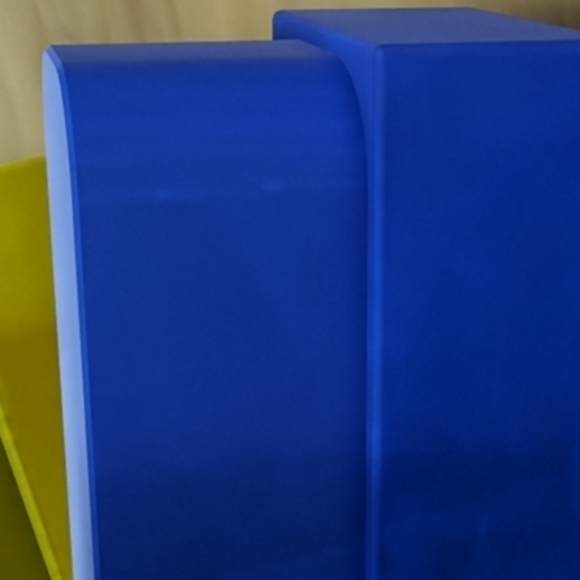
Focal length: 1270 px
Looking through the camera, the long blue block at (333, 224) is about 90 millimetres away.
Measured from the camera, point (92, 473) is 91 millimetres away.
distance from point (157, 447) to the long blue block at (333, 224) is roughly 20 millimetres
Measured from the camera, the farther of point (64, 522) and point (232, 426) is point (64, 522).
Straight-line distance, point (402, 433) to point (64, 522): 81 millimetres.
The range from the camera to point (402, 433) is 94 millimetres.
The range from the camera to point (80, 512) is 104 millimetres.
From where the picture was taken, point (157, 447) is about 91 millimetres away.
